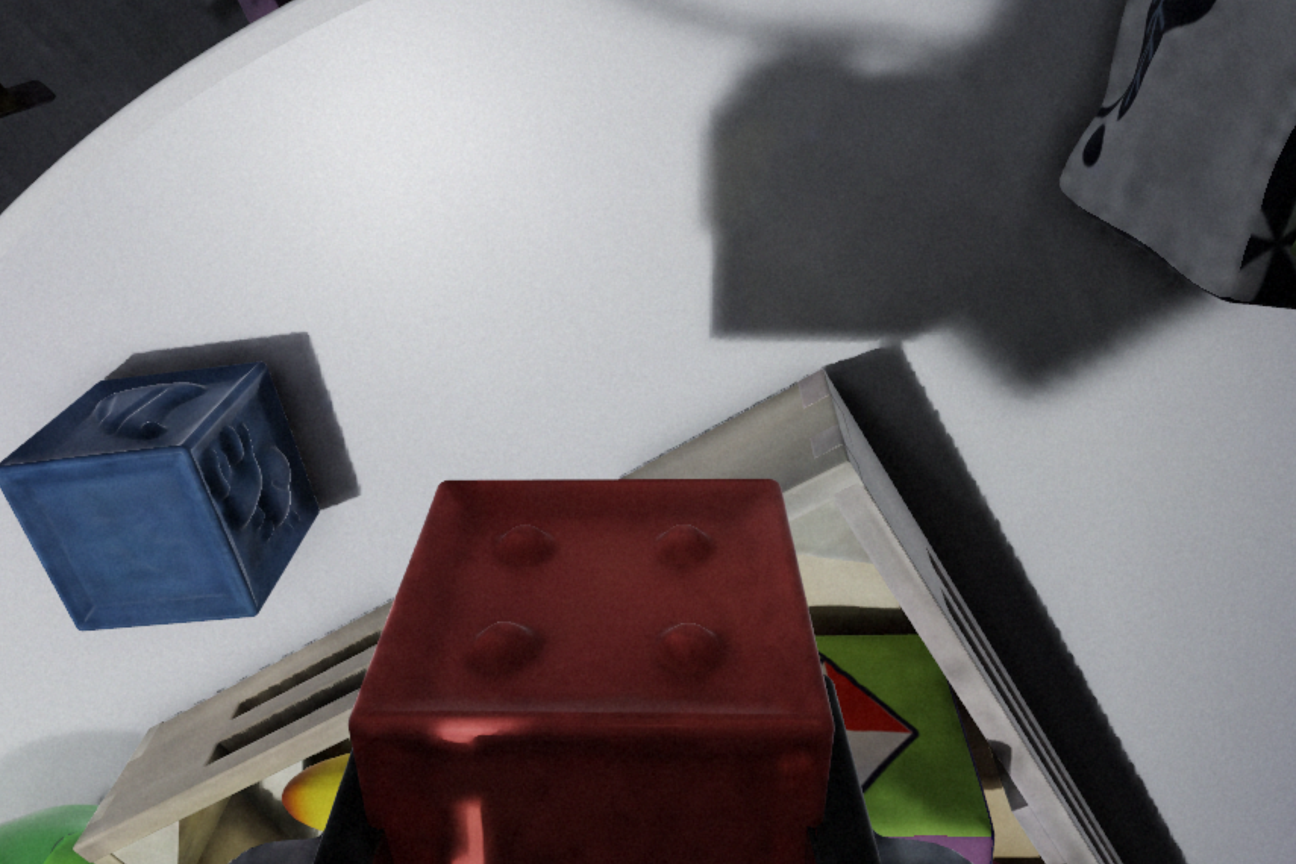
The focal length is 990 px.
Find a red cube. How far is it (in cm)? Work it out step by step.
Location: (622, 764)
Edges: (356, 701), (829, 701)
Apparent size = 829 - 356 = 473 px
True size ≈ 5.2 cm
Depth = focal length × true size / apparent size = 990 × 5.2 / 473 = 10.9 cm
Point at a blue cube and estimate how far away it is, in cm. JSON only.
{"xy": [108, 491], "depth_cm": 25.5}
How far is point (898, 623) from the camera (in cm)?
32.3
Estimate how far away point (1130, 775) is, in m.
0.356
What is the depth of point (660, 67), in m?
0.246
